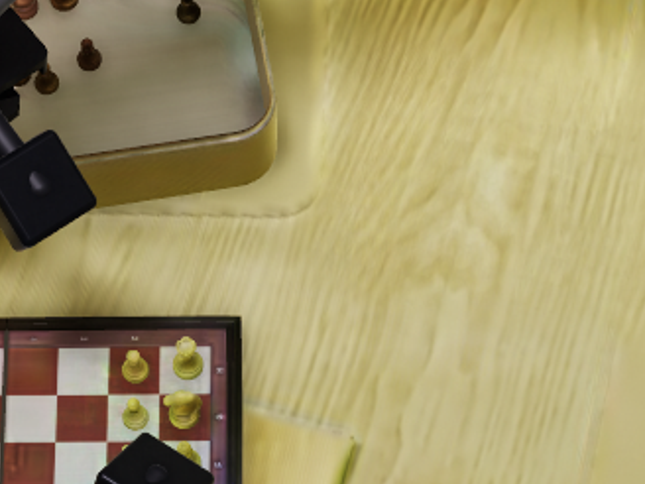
Seen from the camera, the surface at x=221, y=345 lies at a depth of 1.65 m.
The estimated depth of the surface at x=32, y=22 from the camera is 1.76 m.
The estimated depth of the surface at x=168, y=404 from the camera is 1.62 m.
Measured from the camera, the surface at x=166, y=351 is 1.65 m away.
From the lens, the surface at x=221, y=160 is about 1.68 m away.
